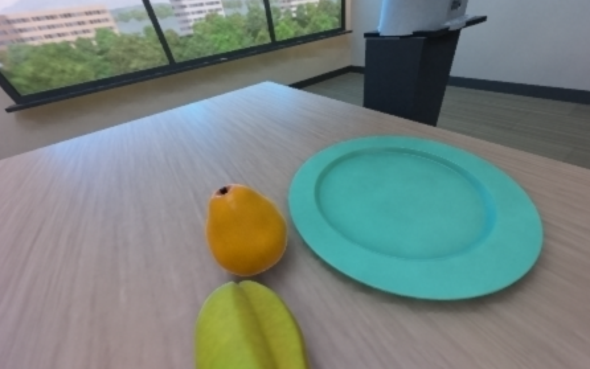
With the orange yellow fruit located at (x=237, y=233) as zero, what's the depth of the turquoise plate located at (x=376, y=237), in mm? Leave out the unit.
40
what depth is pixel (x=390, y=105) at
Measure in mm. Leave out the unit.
512
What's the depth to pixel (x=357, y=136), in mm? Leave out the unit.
378
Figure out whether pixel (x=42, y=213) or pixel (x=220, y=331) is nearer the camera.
pixel (x=220, y=331)
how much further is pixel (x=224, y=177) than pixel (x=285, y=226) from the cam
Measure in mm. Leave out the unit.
141
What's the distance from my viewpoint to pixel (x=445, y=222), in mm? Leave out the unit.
211
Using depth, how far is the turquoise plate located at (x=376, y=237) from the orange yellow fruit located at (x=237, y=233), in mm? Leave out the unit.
130
